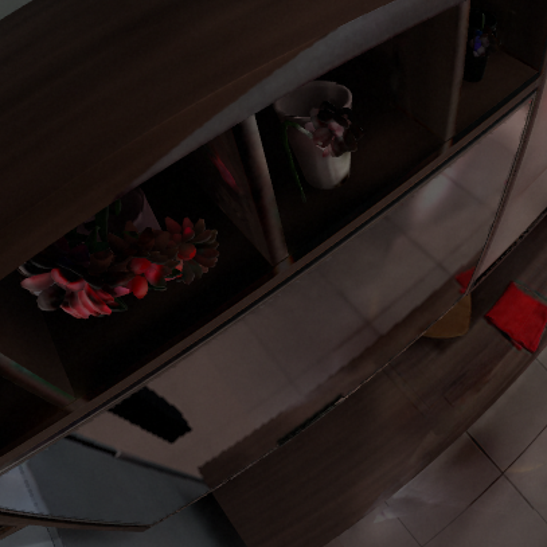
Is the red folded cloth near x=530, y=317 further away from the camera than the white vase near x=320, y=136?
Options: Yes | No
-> Yes
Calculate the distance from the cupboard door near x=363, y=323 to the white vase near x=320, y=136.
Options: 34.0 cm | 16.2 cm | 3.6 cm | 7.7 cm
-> 34.0 cm
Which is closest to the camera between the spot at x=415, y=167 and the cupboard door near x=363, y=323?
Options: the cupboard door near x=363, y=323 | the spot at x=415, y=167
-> the spot at x=415, y=167
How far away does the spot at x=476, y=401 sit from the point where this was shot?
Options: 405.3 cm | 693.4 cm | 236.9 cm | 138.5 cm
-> 138.5 cm
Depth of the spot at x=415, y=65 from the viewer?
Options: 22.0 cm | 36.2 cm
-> 36.2 cm
